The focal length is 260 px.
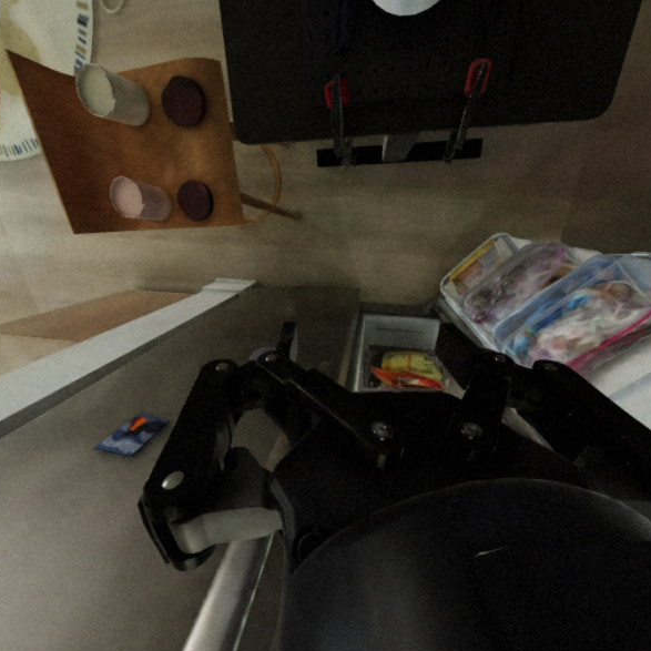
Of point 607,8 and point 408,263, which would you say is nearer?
point 607,8

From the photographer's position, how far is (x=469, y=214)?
42.84 inches

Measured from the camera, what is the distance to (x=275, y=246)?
1.297 meters

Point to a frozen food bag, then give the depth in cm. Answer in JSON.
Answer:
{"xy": [404, 377], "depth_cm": 91.7}

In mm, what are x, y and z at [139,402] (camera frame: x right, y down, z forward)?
(-331, 136, 479)

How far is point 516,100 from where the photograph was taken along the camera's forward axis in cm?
38.7

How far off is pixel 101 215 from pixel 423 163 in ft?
3.655

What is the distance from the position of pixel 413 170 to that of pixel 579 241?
2.420 ft

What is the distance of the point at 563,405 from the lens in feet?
0.321

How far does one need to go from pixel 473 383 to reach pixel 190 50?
1.610 metres

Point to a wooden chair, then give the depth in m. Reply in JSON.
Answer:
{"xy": [159, 158], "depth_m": 0.669}

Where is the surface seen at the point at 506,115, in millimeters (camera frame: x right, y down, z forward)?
(281, -325, 396)

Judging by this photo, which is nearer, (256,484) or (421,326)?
(256,484)

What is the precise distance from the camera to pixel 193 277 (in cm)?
144.9

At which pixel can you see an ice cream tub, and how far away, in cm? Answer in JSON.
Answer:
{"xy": [130, 100], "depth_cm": 57.3}

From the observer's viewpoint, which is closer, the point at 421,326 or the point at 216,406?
the point at 216,406

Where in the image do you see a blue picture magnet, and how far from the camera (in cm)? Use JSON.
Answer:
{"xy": [144, 431], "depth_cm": 40.2}

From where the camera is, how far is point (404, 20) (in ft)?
1.219

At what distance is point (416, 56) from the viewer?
0.383 metres

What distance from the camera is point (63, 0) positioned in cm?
106.7

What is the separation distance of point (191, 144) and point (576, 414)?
2.702 feet
